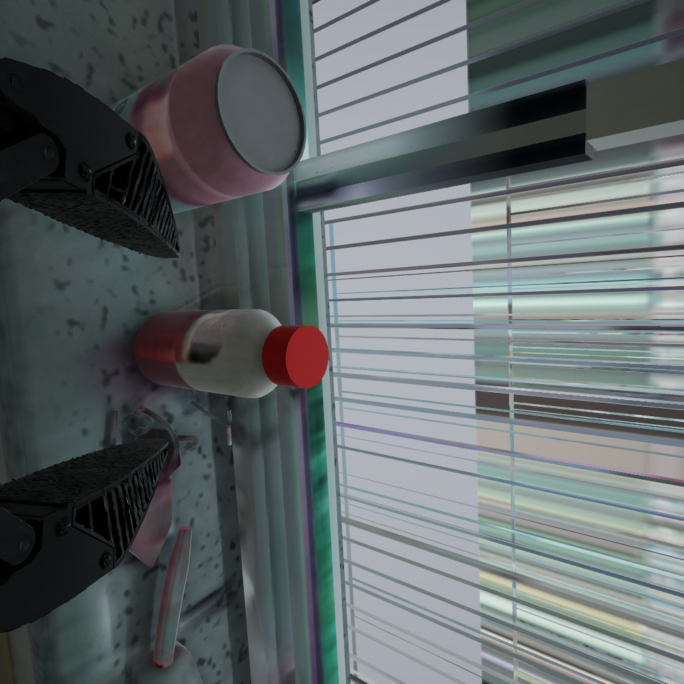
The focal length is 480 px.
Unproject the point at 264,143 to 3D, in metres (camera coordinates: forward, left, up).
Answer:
(0.225, 0.037, 0.094)

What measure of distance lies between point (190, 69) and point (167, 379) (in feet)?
0.53

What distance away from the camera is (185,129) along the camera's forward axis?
0.21 m

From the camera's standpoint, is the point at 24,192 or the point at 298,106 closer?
the point at 24,192

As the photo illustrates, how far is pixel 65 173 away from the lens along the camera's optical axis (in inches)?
4.39

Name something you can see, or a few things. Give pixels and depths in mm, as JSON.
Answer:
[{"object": "red-capped bottle", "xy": [167, 349], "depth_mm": 264}]

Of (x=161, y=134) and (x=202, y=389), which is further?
(x=202, y=389)

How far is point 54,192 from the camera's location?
121 mm

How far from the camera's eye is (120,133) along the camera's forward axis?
132 millimetres

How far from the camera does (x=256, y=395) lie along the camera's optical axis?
0.823ft

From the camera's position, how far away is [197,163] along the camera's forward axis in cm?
22.0

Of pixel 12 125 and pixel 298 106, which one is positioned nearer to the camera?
pixel 12 125

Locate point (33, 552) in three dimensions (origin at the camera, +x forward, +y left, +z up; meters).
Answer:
(0.109, 0.070, -0.048)

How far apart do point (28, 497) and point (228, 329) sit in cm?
12.7

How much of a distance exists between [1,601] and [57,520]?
0.02 metres

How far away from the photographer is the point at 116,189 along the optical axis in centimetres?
13.1

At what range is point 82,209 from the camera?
0.439 feet

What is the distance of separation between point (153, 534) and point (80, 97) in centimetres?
25.4
